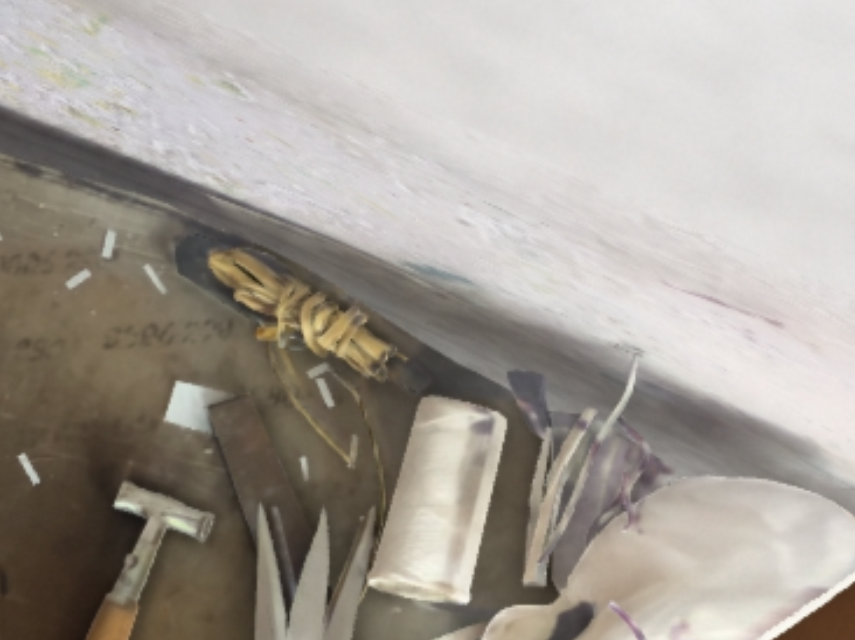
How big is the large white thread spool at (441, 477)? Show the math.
True size ≈ 12.0 cm
Edge pixels: (416, 597), (459, 399)
Size in the image = √((459 - 416)² + (597 - 399)²) = 203 px
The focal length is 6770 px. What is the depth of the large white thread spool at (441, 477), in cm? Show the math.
Distance from the camera = focal length × true size / size in the image = 6770 × 12.0 / 203 = 400.2 cm
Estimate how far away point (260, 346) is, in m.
3.919
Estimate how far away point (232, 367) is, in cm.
392.1
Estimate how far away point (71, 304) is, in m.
3.933
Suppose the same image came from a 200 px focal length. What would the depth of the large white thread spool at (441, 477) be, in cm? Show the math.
Distance from the camera = focal length × true size / size in the image = 200 × 12.0 / 203 = 11.8 cm
